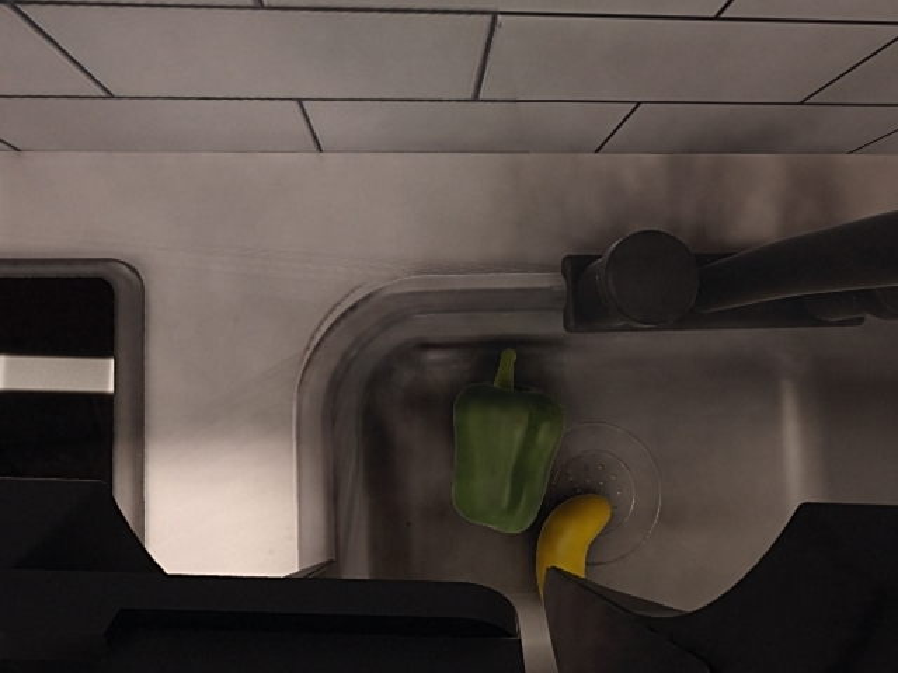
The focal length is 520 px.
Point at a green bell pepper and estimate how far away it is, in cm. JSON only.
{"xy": [487, 488], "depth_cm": 19.7}
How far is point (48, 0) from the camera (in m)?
0.104
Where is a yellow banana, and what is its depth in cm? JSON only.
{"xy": [564, 543], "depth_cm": 21.7}
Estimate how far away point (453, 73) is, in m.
0.134
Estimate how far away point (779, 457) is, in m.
0.248
